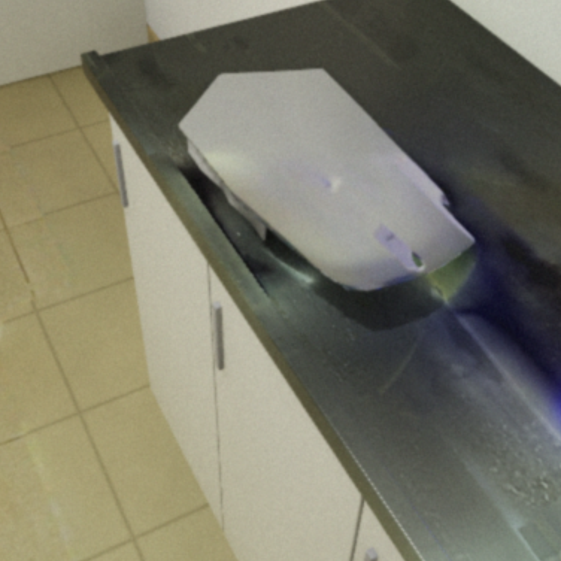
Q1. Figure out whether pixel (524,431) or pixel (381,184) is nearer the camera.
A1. pixel (524,431)

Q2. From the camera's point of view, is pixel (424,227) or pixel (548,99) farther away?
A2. pixel (548,99)

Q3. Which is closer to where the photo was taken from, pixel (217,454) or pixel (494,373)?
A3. pixel (494,373)

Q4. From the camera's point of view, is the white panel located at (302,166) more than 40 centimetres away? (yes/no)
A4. yes

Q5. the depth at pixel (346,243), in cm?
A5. approx. 84.3 centimetres

